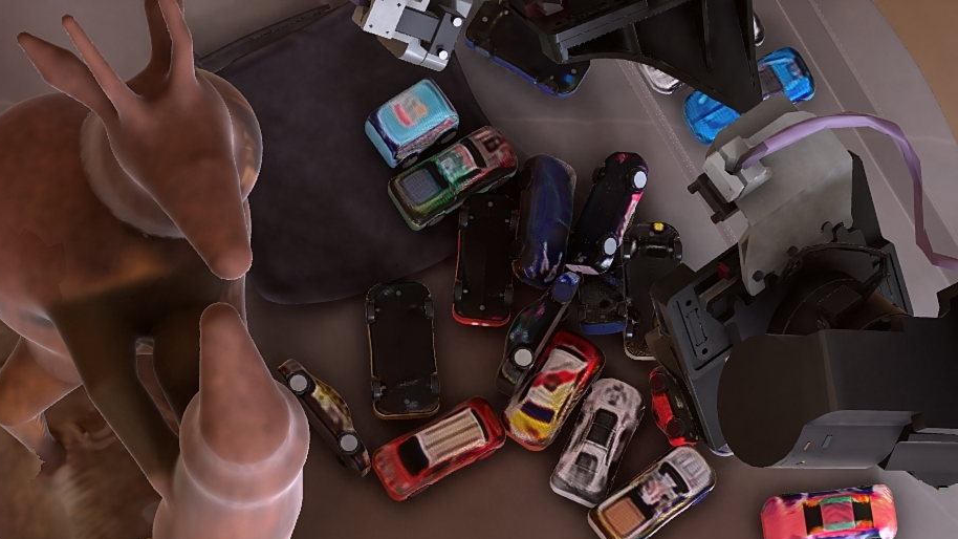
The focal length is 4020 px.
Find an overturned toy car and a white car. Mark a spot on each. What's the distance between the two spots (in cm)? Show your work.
Overturned toy car: pixel (483, 221), depth ≈ 204.8 cm
White car: pixel (597, 449), depth ≈ 201.8 cm
Difference in the image plane ≈ 12.8 cm
Depth difference = 204.8 − 201.8 = 3.0 cm
Distance = √(difference in the image plane² + depth difference²) = √(12.8² + 3.0²) = 13.1 cm
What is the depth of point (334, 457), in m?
2.030
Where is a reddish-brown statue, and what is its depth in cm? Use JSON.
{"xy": [72, 189], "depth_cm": 170.6}
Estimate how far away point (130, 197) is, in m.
1.657
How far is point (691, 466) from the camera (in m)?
2.020
